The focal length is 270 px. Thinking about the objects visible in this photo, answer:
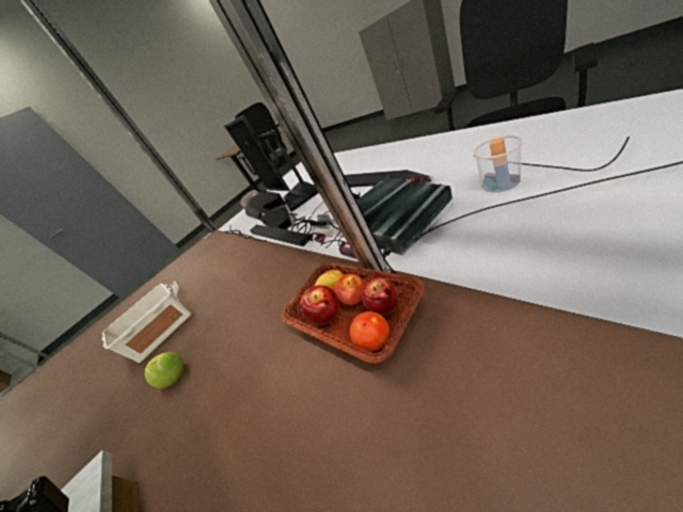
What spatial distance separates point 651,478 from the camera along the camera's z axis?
26.7 cm

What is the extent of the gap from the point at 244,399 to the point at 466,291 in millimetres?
503

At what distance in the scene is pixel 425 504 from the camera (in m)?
0.324

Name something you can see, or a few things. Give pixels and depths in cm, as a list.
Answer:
- white plastic box (151, 326): 83.0 cm
- green apple (172, 363): 67.1 cm
- orange fruit (372, 336): 46.4 cm
- red apple (320, 312): 54.5 cm
- clear tub (505, 174): 64.8 cm

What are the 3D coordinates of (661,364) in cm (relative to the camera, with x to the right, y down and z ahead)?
(39.1, 13.2, 32.4)

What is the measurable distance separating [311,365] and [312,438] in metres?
0.133

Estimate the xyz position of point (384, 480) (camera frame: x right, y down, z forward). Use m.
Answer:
(0.058, 0.303, 0.357)

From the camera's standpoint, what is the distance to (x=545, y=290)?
45.2 cm

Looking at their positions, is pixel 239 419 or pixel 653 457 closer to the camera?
pixel 653 457

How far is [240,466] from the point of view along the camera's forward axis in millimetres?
455

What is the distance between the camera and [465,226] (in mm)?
650

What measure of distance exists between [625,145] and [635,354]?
55.3 cm

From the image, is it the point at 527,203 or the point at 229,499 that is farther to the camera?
the point at 527,203

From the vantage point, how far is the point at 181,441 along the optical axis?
546 millimetres

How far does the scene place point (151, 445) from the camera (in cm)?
57.2

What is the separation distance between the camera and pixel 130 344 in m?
0.800

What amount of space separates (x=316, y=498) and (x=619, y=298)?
0.532m

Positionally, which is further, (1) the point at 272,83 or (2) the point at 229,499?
(2) the point at 229,499
